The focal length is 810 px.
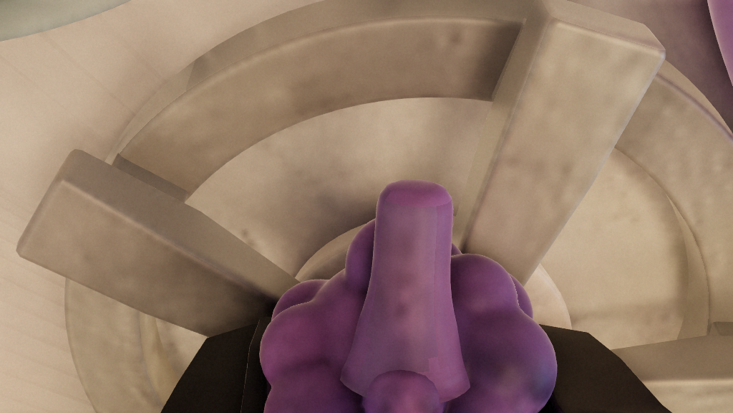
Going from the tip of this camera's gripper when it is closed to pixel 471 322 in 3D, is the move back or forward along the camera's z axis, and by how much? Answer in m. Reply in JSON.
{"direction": "back", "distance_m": 0.031}

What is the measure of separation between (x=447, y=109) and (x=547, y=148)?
0.028 meters

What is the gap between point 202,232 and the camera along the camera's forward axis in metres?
0.124

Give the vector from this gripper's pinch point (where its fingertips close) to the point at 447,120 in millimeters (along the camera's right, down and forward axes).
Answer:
(9, -39, 4)

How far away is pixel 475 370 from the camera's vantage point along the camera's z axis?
0.097m

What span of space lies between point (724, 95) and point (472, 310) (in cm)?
6.4

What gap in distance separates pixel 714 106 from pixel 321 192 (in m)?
0.067

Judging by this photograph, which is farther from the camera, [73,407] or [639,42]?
[73,407]

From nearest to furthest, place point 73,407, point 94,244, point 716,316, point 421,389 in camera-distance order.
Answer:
point 421,389 → point 94,244 → point 716,316 → point 73,407

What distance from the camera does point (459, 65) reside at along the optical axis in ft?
0.388

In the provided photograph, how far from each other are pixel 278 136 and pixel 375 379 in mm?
55

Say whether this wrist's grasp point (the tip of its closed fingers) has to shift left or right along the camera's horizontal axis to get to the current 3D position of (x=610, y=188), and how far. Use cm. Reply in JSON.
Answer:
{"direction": "right", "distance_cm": 3.8}

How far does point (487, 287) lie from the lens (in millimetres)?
101

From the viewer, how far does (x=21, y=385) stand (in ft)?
0.554

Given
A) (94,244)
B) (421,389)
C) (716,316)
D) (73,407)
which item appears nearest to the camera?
(421,389)

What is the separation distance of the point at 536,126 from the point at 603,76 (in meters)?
0.010

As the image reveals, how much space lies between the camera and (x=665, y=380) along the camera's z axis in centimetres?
13.4

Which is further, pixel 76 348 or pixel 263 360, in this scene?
pixel 76 348

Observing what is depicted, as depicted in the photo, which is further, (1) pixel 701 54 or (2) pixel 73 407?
(2) pixel 73 407

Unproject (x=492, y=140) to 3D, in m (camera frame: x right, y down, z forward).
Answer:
(0.018, -0.009, 0.112)

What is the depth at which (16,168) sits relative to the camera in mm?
141

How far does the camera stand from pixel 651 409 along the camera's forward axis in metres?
0.100

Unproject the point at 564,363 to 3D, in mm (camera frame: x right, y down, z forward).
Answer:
(27, 21, 111)

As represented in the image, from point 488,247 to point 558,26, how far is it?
3.4 cm

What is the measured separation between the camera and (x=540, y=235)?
11.8 cm

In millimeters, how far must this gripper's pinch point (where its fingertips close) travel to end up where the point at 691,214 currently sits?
54

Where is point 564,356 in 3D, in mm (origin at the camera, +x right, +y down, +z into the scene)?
(28, 21, 113)
